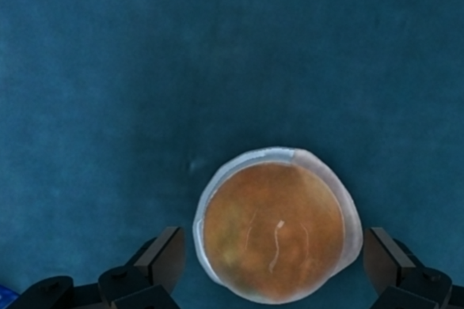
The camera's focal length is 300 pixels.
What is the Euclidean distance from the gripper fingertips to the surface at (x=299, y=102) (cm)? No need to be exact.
about 8 centimeters
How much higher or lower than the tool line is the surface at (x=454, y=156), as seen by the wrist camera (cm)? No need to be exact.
up: 4 centimeters
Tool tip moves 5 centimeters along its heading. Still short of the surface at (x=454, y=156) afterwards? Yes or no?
no
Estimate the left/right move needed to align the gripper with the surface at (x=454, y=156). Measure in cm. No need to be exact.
right: 10 centimeters
